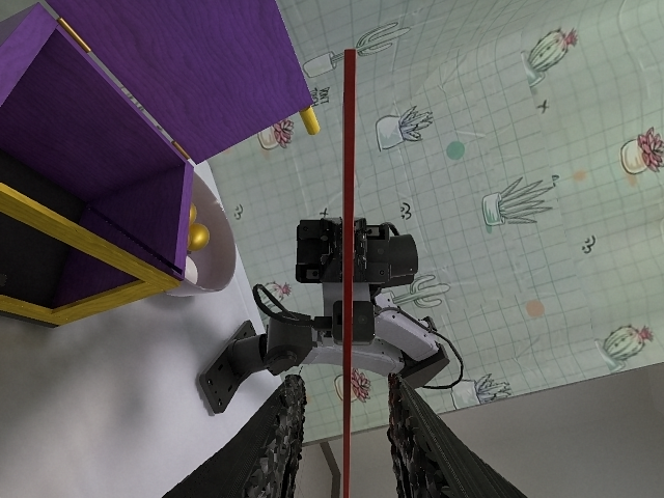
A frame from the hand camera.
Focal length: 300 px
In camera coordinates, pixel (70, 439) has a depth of 28 centimeters.
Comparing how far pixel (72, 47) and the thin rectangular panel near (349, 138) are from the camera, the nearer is the thin rectangular panel near (349, 138).
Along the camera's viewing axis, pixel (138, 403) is 35 centimeters out.
